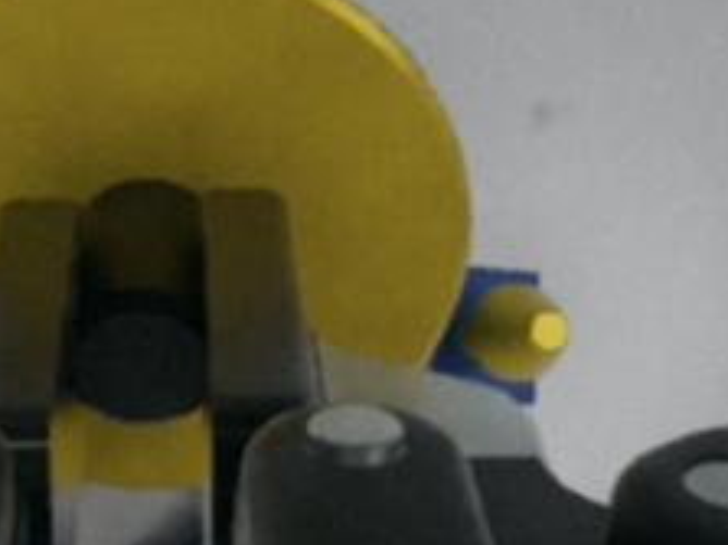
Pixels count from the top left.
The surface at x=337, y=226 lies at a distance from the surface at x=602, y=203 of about three inches.
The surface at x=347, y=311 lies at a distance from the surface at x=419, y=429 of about two inches.
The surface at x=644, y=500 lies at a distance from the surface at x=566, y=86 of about five inches.
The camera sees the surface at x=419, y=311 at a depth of six inches.
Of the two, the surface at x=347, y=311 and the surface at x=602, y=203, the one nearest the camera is the surface at x=347, y=311.
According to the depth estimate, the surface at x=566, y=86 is eight inches from the camera.
